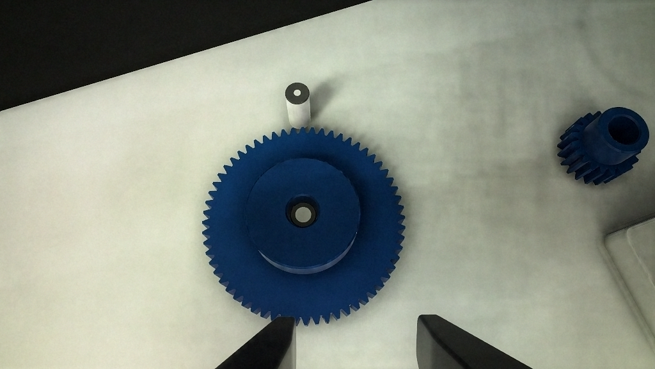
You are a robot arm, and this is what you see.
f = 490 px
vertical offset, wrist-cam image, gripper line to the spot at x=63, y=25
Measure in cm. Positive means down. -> -7.6
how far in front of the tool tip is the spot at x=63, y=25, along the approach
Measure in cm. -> 10.4
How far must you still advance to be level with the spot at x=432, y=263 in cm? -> 4.8
